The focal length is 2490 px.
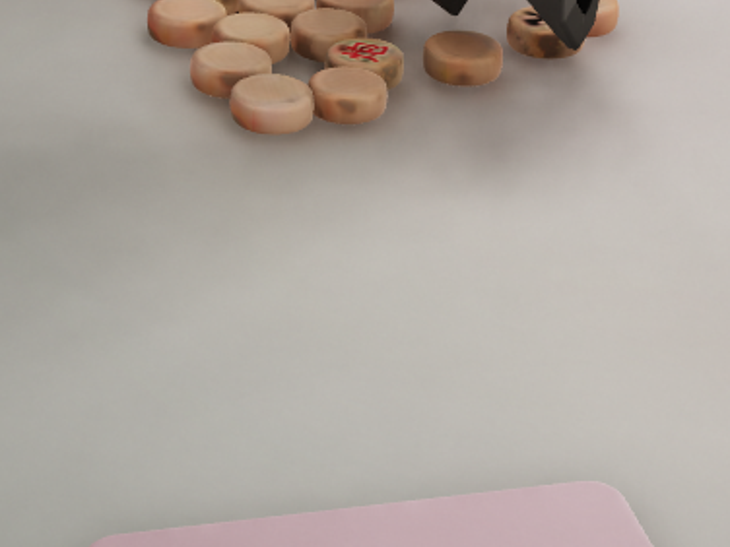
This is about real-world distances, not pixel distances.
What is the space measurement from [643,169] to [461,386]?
0.488 feet

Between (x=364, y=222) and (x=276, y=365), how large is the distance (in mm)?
88

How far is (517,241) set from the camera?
749 mm

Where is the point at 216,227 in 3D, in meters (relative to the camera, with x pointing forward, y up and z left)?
(0.749, 0.014, 0.044)

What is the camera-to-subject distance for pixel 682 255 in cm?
74.5

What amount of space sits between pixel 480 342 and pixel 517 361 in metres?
0.01

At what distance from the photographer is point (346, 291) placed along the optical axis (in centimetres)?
71.8

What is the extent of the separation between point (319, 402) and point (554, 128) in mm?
188

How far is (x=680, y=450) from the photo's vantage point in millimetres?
652

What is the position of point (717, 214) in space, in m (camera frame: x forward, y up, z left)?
(0.769, 0.018, -0.109)

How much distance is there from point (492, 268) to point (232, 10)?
0.20m

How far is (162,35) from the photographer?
2.816 feet

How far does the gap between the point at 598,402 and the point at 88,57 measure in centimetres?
26.2

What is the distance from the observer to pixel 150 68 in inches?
33.27

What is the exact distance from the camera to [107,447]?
64.4cm

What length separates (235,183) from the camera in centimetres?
77.4

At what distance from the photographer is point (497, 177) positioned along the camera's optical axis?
0.79m

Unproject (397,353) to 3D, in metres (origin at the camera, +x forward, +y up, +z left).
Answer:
(0.689, -0.022, -0.009)
